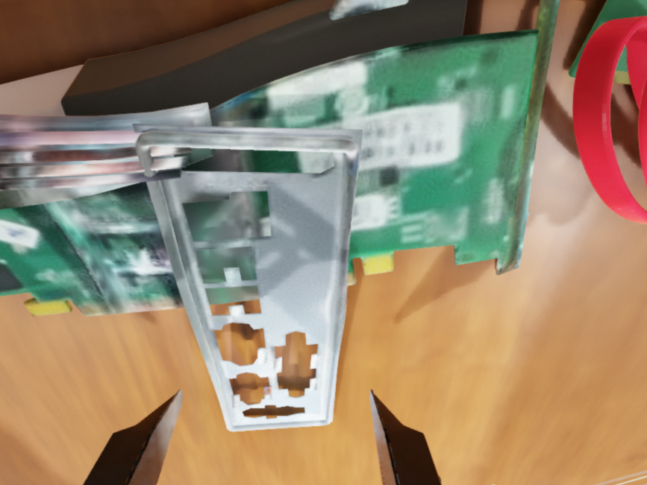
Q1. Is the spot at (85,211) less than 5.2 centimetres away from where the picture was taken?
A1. No.

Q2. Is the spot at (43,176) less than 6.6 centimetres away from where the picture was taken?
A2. No.

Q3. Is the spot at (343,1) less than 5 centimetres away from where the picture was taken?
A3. No.

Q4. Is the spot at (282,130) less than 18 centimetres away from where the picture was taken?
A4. Yes.

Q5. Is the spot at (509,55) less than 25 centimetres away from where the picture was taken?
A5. Yes.

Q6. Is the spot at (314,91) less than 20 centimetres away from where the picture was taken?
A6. Yes.

